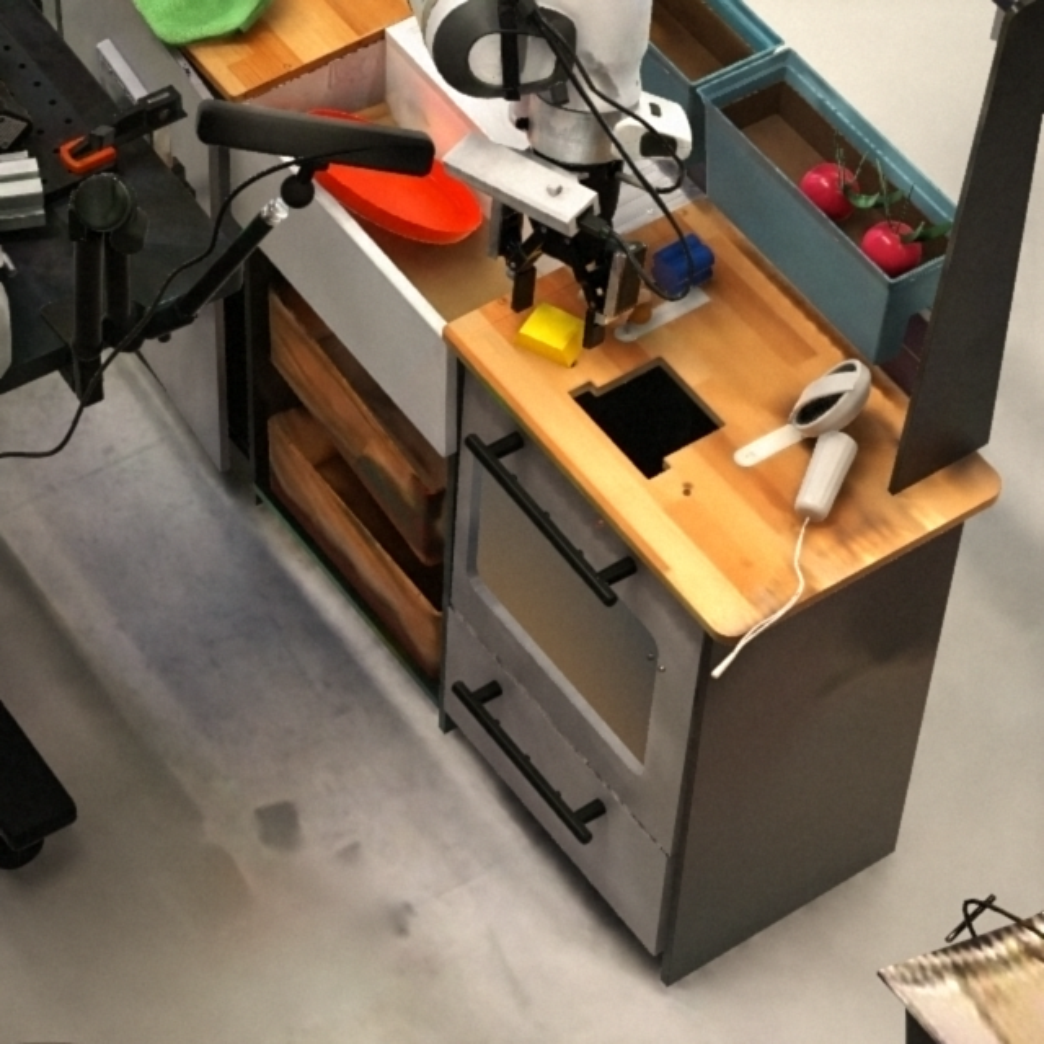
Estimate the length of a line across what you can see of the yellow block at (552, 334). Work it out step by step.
Real span: about 4.3 cm
Endpoints: (542, 357), (563, 311)
Span in the image = sqrt((563 - 542)^2 + (357 - 311)^2) = 51 px
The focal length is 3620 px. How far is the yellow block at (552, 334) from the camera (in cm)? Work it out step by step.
Depth = focal length * real span / span in the image = 3620 * 4.3 / 51 = 305.2 cm
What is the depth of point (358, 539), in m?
3.46
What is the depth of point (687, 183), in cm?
314.4
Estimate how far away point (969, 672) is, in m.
3.54
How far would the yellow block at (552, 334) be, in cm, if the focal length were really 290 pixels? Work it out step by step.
Depth = focal length * real span / span in the image = 290 * 4.3 / 51 = 24.5 cm
